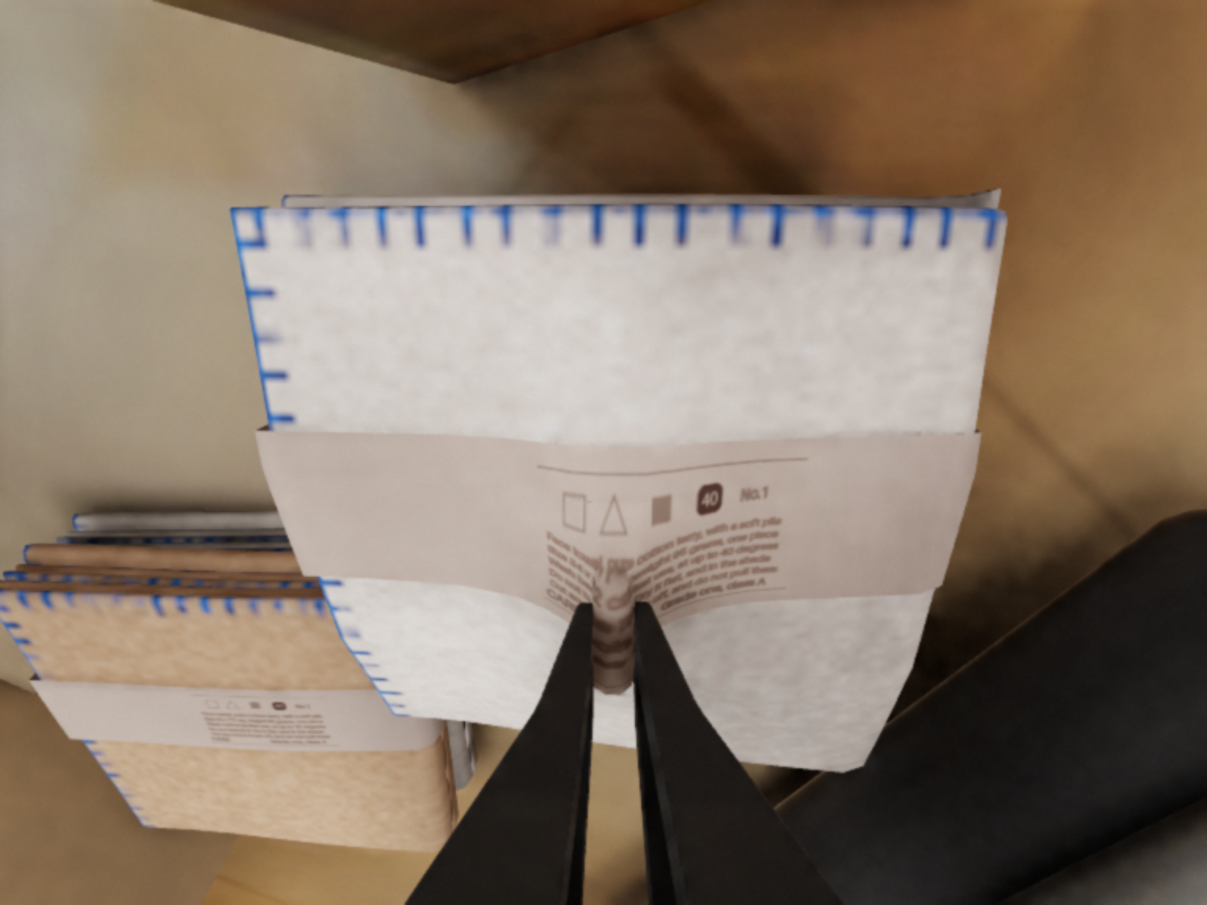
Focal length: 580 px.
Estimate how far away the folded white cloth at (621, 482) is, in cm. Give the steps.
True span ≈ 16.8 cm
Edge pixels: (268, 486), (972, 480)
Span in the image = sqrt((972 - 268)^2 + (486 - 480)^2) = 704 px
Depth = focal length * true span / span in the image = 580 * 16.8 / 704 = 13.8 cm
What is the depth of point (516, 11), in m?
0.122
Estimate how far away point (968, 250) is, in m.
0.123
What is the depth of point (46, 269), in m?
0.224
